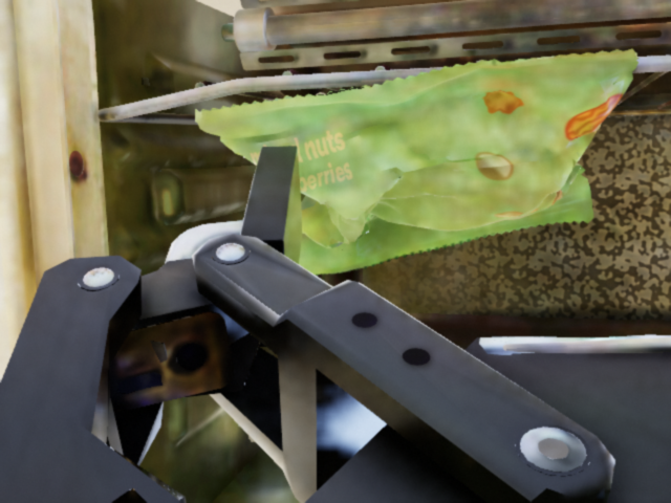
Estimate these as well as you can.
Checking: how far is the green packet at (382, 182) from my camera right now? 0.166 meters
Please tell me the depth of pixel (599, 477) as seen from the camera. 0.074 meters
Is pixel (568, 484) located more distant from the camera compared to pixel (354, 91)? nope
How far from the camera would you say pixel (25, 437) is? 0.085 meters
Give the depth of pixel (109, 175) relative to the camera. 0.200 meters
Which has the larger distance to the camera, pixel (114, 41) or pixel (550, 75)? pixel (114, 41)
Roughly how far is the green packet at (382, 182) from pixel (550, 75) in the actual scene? 0.039 meters
